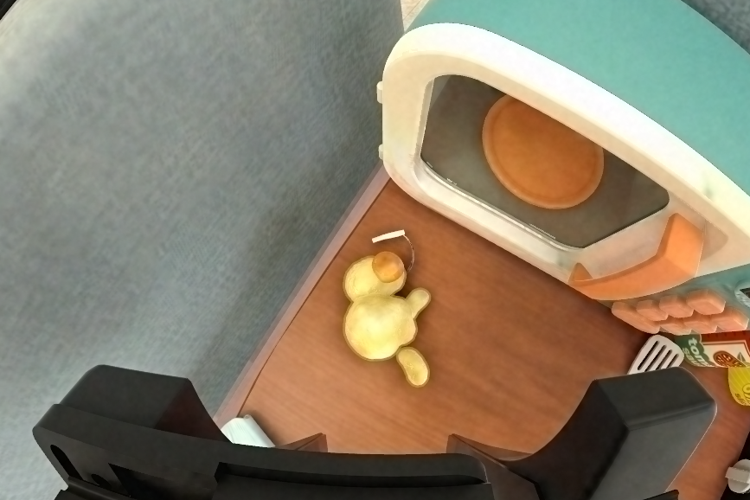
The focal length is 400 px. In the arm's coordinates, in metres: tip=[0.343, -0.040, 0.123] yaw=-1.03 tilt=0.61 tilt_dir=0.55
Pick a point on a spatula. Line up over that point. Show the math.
Spatula: pixel (666, 341)
Going straight down, the gripper lands at: (386, 409)
Gap right in the image ≈ 0.185 m
Gap up in the image ≈ 0.032 m
Image right, in the arm's axes = (cos(yaw), sin(yaw)) = (cos(-1.03), sin(-1.03)) = (0.515, -0.857)
Image up, in the arm's axes = (-sin(yaw), cos(yaw)) = (0.857, 0.515)
Move = gap right * image right + gap up * image up = 0.185 * (0.515, -0.857) + 0.032 * (0.857, 0.515) = (0.123, -0.142) m
Goal = tip + move = (0.343, -0.040) + (0.123, -0.142) = (0.466, -0.182) m
Length of the move = sqrt(0.123^2 + (-0.142)^2) = 0.188 m
Lined up before moving (within 0.02 m)? 0.188 >= 0.02, so no
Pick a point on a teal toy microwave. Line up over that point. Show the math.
Teal toy microwave: pixel (536, 143)
Going straight down, the gripper lands at: (386, 409)
Gap right in the image ≈ 0.057 m
Gap up in the image ≈ 0.116 m
Image right, in the arm's axes = (cos(yaw), sin(yaw)) = (cos(-1.03), sin(-1.03)) = (0.515, -0.857)
Image up, in the arm's axes = (-sin(yaw), cos(yaw)) = (0.857, 0.515)
Move = gap right * image right + gap up * image up = 0.057 * (0.515, -0.857) + 0.116 * (0.857, 0.515) = (0.129, 0.011) m
Goal = tip + move = (0.343, -0.040) + (0.129, 0.011) = (0.472, -0.029) m
Length of the move = sqrt(0.129^2 + 0.011^2) = 0.129 m
Lined up before moving (within 0.02 m)? 0.129 >= 0.02, so no
